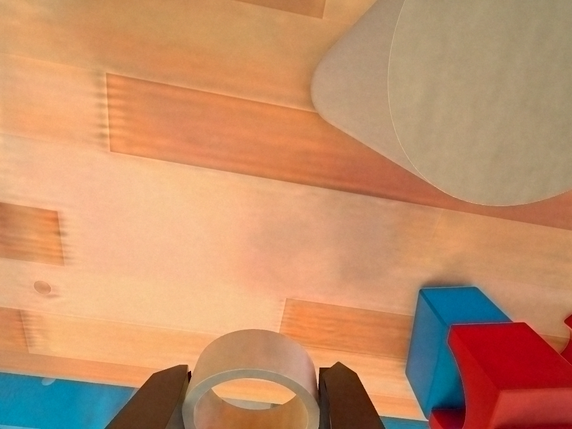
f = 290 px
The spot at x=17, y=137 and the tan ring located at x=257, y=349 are 125 millimetres apart.
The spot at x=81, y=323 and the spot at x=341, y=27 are 183 millimetres apart.
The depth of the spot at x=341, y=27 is 101 millimetres.
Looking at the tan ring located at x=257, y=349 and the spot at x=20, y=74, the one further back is the spot at x=20, y=74.
